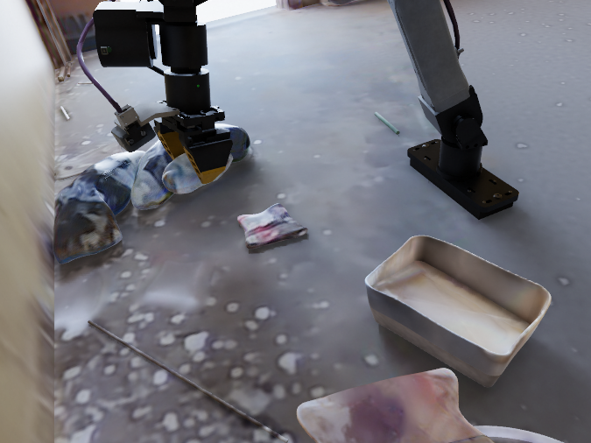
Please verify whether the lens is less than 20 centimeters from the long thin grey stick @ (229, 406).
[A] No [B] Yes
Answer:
[A]
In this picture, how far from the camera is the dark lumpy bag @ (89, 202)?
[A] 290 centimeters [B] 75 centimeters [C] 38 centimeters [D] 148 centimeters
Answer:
[B]
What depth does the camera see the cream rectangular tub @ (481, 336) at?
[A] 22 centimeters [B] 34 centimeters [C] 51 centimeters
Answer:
[C]
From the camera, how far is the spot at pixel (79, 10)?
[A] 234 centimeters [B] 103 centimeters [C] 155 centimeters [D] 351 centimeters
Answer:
[C]
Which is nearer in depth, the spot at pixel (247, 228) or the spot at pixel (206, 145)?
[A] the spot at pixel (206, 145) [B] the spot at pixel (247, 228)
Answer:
[A]
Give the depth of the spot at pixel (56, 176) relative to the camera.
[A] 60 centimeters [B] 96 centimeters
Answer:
[B]
